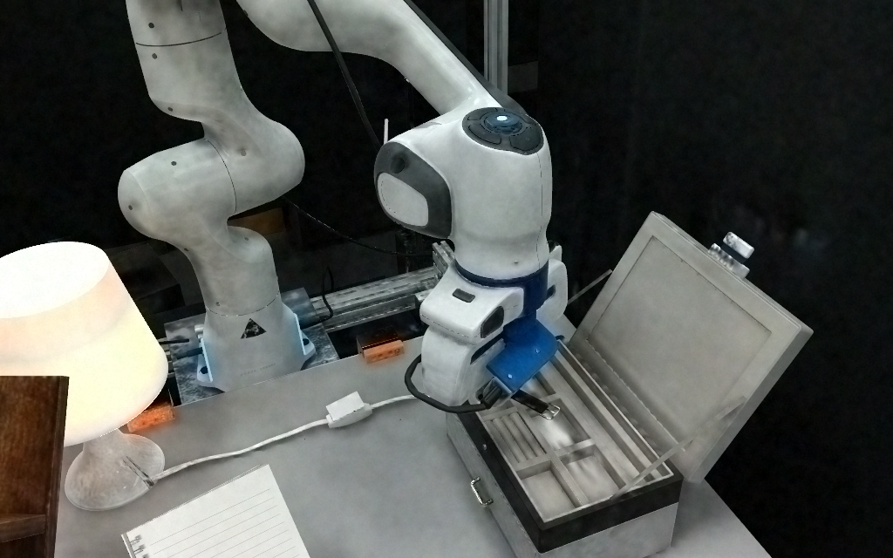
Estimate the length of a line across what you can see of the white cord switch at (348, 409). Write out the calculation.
Real span ≈ 5.1 cm
Edge pixels: (327, 420), (364, 402)
Span in pixels = √((364 − 327)² + (420 − 402)²) = 41 px
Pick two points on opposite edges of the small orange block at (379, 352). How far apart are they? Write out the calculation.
Real span ≈ 5.8 cm
Edge pixels: (364, 357), (403, 346)
Span in pixels = √((403 − 364)² + (357 − 346)²) = 41 px
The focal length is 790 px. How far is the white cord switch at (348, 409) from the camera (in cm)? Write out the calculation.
Distance = focal length × real span ÷ span in pixels = 790 × 5.1 ÷ 41 = 98.3 cm
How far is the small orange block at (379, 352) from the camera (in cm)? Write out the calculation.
Distance = focal length × real span ÷ span in pixels = 790 × 5.8 ÷ 41 = 111.8 cm
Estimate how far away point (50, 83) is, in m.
1.60
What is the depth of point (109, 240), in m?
1.81
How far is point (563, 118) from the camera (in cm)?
158.6
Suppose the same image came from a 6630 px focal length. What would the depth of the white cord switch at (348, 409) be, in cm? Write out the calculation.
Distance = focal length × real span ÷ span in pixels = 6630 × 5.1 ÷ 41 = 824.7 cm
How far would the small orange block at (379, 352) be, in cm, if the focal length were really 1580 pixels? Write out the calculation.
Distance = focal length × real span ÷ span in pixels = 1580 × 5.8 ÷ 41 = 223.5 cm
